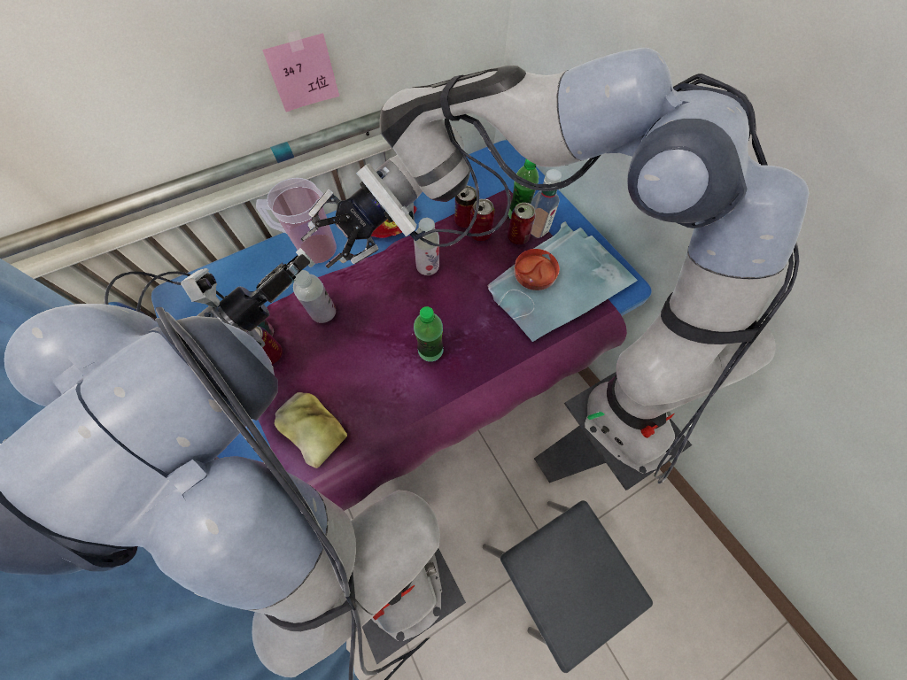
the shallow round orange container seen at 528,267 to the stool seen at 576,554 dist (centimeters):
79.8
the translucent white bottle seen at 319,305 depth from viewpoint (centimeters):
95.6
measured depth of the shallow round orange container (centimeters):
107.8
